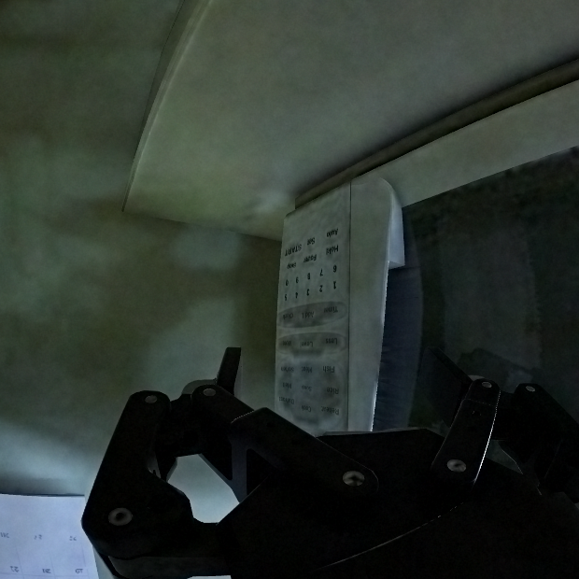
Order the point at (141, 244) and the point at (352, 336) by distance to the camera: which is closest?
the point at (352, 336)
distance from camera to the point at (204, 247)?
41.4 centimeters
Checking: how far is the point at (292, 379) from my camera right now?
27.4 centimeters
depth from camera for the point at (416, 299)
19.7 centimeters
